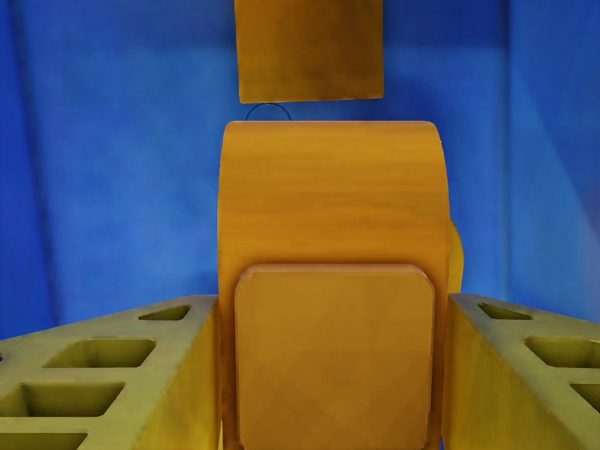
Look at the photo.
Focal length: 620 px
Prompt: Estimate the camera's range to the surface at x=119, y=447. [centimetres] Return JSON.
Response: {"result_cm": 4.9}

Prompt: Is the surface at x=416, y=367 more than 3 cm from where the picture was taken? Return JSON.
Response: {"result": true}

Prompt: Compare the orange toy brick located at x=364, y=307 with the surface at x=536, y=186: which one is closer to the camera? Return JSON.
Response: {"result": "orange toy brick located at x=364, y=307"}

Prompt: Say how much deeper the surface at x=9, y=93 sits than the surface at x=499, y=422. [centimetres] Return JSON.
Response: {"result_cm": 8.4}

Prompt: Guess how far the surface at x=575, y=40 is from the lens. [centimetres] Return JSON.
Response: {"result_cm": 12.2}

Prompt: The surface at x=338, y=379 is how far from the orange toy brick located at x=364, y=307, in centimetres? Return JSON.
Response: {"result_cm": 1.1}

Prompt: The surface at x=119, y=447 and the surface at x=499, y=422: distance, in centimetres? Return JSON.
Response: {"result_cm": 4.1}

